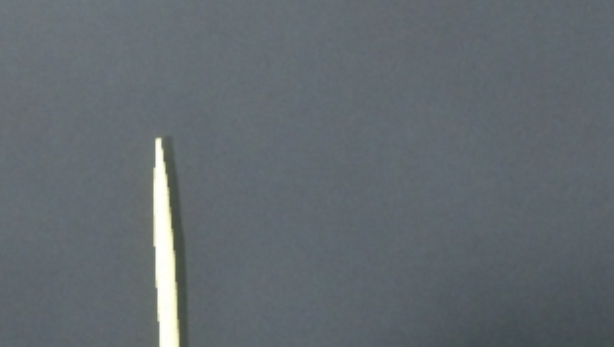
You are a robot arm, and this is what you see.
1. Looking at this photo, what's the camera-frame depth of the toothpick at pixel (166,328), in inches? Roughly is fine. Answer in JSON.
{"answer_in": 4}
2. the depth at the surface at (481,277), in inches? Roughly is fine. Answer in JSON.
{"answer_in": 4}
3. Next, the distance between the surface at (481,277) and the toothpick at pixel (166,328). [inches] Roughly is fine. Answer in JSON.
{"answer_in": 1}
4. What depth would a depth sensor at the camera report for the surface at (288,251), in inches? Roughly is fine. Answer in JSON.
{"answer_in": 4}
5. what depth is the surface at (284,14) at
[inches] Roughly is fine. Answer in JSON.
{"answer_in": 4}
